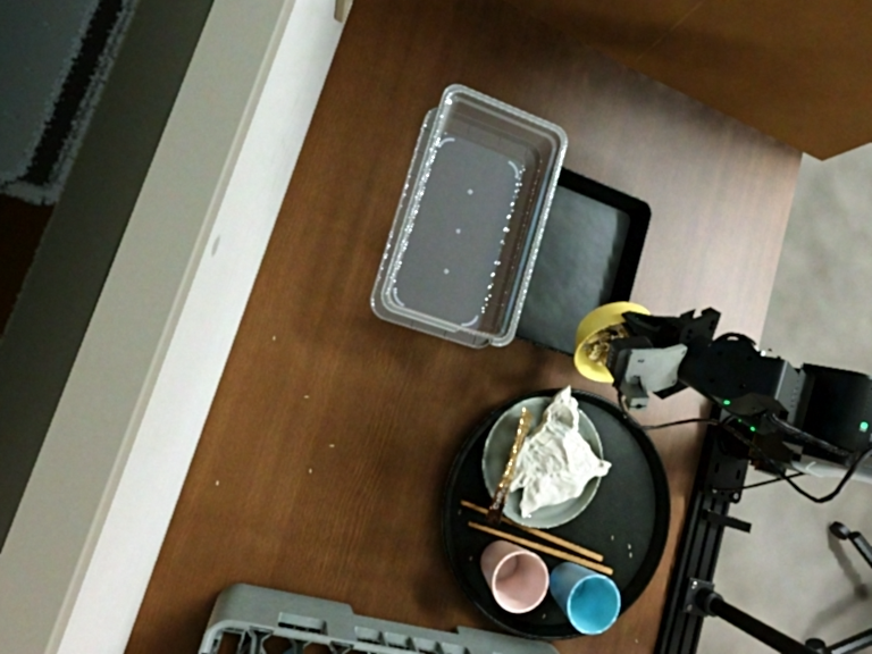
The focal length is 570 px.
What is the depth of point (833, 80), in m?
0.817
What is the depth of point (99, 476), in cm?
36.8
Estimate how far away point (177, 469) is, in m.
0.649
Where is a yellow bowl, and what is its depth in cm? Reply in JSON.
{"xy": [584, 365], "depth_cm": 77.6}
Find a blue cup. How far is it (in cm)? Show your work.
Position in the image: (598, 597)
Edge pixels: (565, 614), (603, 575)
Size in pixels = sqrt((603 - 565)^2 + (614 - 575)^2) = 54 px
True size: about 7.2 cm
Distance = focal length * true size / size in pixels = 570 * 7.2 / 54 = 76.0 cm
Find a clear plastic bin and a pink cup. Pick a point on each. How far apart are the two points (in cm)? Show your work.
Clear plastic bin: pixel (491, 246), depth: about 84.4 cm
Pink cup: pixel (509, 579), depth: about 81.3 cm
Gap in the image plane: about 47.7 cm
Depth gap = 84.4 - 81.3 = 3.1 cm
Straight-line distance = sqrt(gap in the image plane^2 + depth gap^2) = sqrt(47.7^2 + 3.1^2) = 47.8 cm
